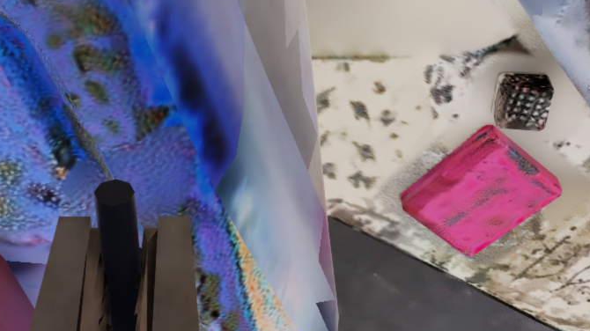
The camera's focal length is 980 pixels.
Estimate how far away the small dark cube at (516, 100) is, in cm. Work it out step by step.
Actual size ≈ 3.8 cm
Opposite edges: (494, 99), (551, 103)
Apparent size = √((551 - 494)² + (103 - 99)²) = 57 px
Distance from the camera = focal length × actual size / apparent size = 980 × 3.8 / 57 = 65.3 cm
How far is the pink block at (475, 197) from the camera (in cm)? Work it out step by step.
Actual size ≈ 9.4 cm
Opposite edges: (433, 233), (529, 154)
Apparent size = √((529 - 433)² + (233 - 154)²) = 124 px
Distance from the camera = focal length × actual size / apparent size = 980 × 9.4 / 124 = 74.3 cm
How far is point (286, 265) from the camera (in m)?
0.306
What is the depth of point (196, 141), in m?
0.263
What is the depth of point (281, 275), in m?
0.304
